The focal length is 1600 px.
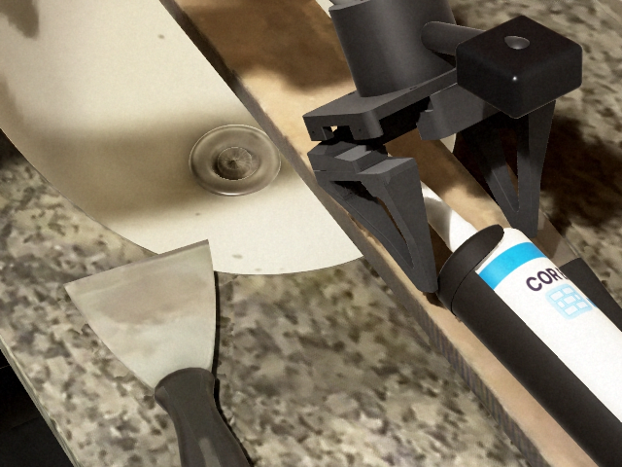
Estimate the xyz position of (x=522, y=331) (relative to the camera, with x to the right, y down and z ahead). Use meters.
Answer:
(0.101, 0.046, 0.763)

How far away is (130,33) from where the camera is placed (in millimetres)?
1162

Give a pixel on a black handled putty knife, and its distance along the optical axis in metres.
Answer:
(159, 311), 0.842 metres

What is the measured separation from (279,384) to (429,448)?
0.084m

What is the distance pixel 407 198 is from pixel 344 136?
0.059 m

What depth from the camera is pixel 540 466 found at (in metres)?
0.784

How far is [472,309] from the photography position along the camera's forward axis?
78.1 cm

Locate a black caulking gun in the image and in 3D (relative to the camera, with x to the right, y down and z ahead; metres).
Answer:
[536, 357], at (0.107, 0.059, 0.758)

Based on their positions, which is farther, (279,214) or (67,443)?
(279,214)

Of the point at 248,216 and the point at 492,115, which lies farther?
the point at 248,216

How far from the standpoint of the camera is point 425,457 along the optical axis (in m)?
0.800

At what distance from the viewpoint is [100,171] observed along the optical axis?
1.097 m

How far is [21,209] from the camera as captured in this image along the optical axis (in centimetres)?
89.1

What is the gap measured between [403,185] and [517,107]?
0.265ft

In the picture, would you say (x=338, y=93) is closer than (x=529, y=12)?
Yes

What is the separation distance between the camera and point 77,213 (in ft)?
2.916

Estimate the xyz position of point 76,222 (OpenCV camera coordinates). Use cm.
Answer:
(-13.0, -0.6, 88.5)

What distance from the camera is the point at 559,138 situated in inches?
36.00

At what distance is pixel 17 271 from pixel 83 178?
0.225m
